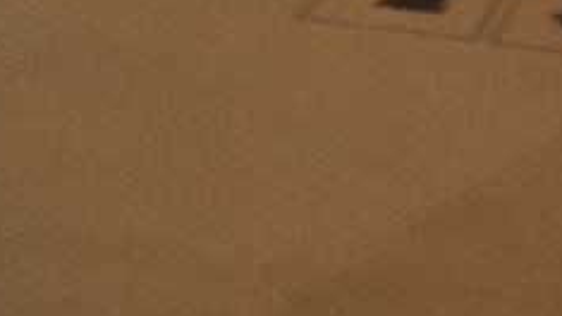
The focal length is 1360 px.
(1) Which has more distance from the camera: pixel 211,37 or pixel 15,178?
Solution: pixel 211,37
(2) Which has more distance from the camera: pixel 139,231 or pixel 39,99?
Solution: pixel 39,99
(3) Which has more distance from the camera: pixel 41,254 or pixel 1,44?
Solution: pixel 1,44
